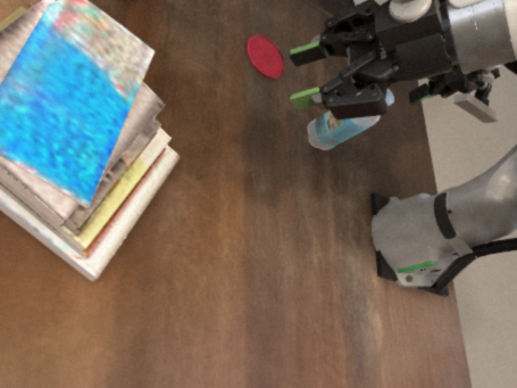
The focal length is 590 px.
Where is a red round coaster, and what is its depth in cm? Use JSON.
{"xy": [268, 58], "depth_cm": 111.9}
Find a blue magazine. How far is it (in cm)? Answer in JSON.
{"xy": [84, 65], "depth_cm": 75.5}
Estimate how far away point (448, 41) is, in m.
0.576
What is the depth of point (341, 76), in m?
0.628
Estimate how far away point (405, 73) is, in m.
0.604
